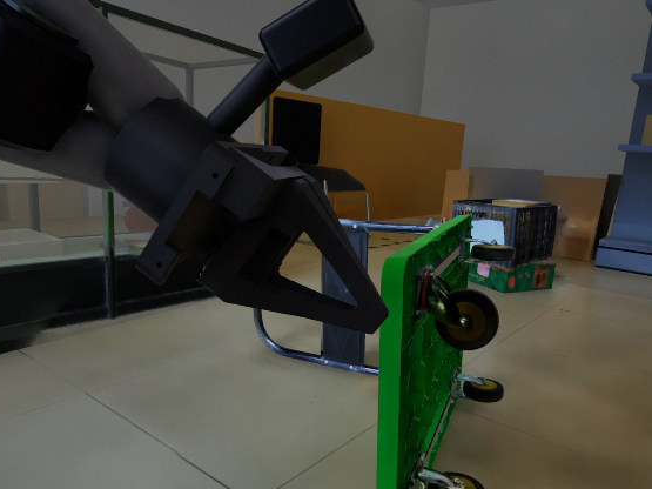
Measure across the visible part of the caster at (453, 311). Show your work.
Real size ≈ 13.1 cm
Opposite edges: (416, 290), (494, 335)
Apparent size = √((494 - 416)² + (335 - 290)²) = 90 px
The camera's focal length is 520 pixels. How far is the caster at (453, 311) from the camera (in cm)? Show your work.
Depth = focal length × real size / apparent size = 520 × 13.1 / 90 = 75.7 cm
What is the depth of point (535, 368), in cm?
159.1
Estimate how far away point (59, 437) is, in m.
1.073
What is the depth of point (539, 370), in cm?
157.5
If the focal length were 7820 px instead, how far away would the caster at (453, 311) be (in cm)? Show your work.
Depth = focal length × real size / apparent size = 7820 × 13.1 / 90 = 1138.2 cm
